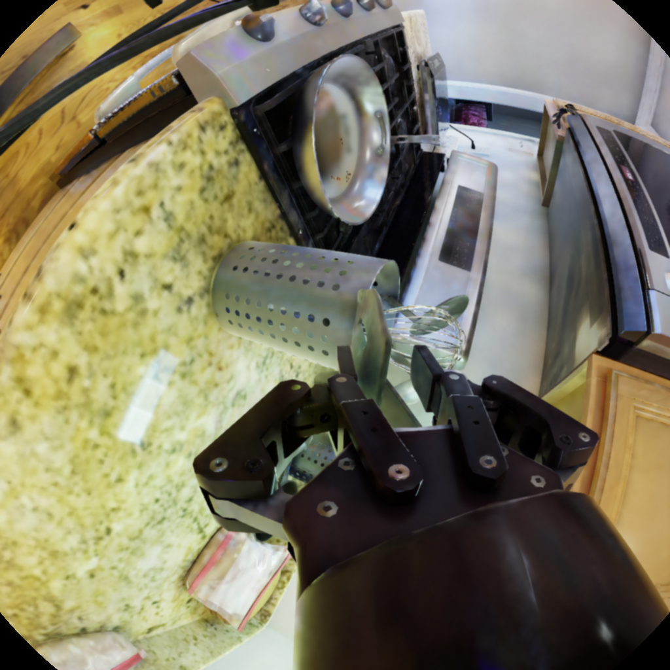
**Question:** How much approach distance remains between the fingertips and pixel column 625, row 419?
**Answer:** 4.1cm

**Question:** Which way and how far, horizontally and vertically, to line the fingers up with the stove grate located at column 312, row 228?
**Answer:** Left 5.5cm, up 7.2cm

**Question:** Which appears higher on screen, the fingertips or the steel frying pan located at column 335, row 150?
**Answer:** The steel frying pan located at column 335, row 150

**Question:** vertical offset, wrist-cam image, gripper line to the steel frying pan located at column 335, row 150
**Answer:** Up 19.9cm

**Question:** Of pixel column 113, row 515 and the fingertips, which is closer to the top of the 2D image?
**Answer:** The fingertips

